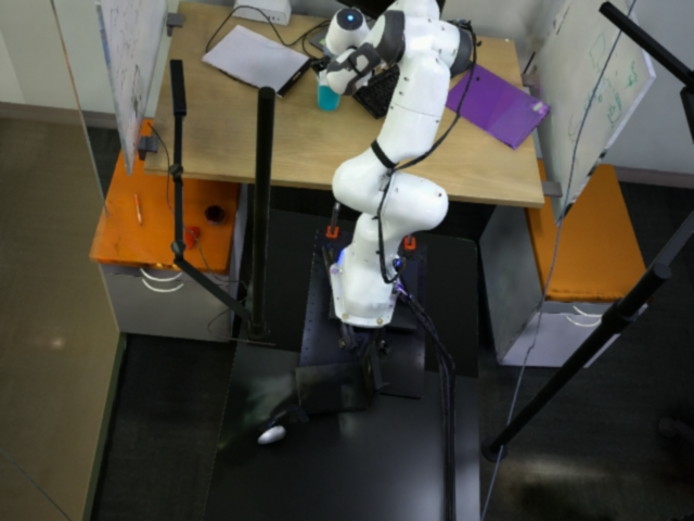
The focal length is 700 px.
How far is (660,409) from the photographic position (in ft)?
8.54

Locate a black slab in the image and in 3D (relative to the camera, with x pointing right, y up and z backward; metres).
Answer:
(345, 386), at (-0.004, -0.297, -1.654)

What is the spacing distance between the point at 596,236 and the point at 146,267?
144.3cm

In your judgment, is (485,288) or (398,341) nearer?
(398,341)

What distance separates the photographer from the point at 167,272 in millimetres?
2125

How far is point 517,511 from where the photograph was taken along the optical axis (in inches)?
91.67

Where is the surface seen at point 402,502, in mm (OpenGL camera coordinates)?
(123, -533, -1554)

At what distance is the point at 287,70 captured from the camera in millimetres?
2241

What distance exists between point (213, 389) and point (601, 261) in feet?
4.48

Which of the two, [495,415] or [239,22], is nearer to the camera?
[239,22]

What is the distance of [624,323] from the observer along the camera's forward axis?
1.08m

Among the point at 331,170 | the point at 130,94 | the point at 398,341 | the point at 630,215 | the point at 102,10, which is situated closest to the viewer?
the point at 102,10

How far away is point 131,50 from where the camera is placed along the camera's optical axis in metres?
1.87

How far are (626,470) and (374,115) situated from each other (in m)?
1.51

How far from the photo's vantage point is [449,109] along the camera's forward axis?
2255 mm

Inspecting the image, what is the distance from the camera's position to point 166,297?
225.1cm

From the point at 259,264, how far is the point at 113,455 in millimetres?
1158

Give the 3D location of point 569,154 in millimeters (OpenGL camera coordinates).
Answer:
(675, 320, -2128)
